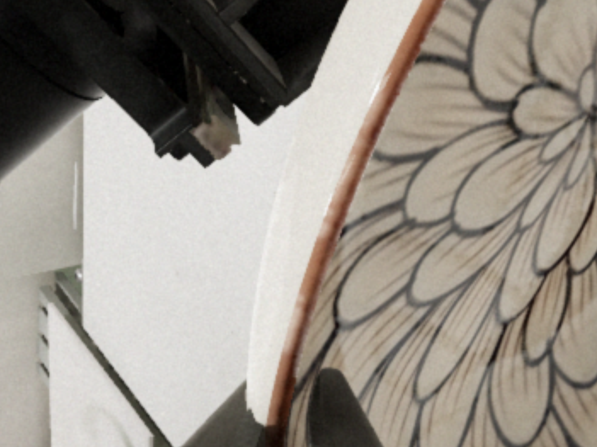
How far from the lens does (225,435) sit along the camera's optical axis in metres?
0.111

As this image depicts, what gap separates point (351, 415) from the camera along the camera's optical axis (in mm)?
119

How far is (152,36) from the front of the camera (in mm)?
278

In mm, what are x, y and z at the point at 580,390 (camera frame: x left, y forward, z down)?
(-65, 240, 38)

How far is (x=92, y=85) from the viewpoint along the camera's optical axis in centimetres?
24.3

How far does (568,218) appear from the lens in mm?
207

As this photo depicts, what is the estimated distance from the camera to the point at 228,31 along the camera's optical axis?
229mm

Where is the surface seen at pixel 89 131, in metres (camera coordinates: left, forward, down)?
(0.148, 0.767, -0.065)

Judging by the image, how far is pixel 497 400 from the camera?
0.730ft

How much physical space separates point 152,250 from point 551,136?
54.1 centimetres

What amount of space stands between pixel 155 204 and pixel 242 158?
128 millimetres

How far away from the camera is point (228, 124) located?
9.00 inches

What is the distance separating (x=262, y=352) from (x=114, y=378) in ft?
2.413

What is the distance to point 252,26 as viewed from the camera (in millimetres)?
250

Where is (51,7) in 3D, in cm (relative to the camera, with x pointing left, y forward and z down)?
(4.9, 21.6, -4.2)
